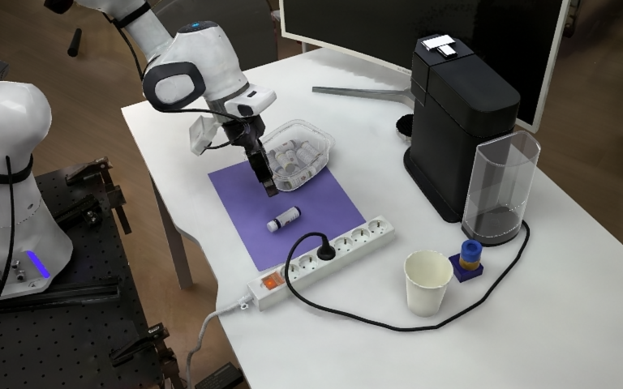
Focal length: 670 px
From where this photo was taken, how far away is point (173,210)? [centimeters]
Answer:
Roughly 148 centimeters
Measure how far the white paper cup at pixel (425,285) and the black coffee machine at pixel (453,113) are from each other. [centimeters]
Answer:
Roughly 34 centimeters
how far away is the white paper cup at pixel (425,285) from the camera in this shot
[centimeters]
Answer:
Roughly 128 centimeters
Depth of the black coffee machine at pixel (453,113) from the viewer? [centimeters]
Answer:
Roughly 129 centimeters
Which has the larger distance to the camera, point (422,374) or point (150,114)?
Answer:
Point (150,114)
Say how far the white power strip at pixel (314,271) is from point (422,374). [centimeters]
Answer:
Roughly 28 centimeters
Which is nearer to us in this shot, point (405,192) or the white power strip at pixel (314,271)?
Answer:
The white power strip at pixel (314,271)
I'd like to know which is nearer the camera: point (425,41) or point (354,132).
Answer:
Point (425,41)
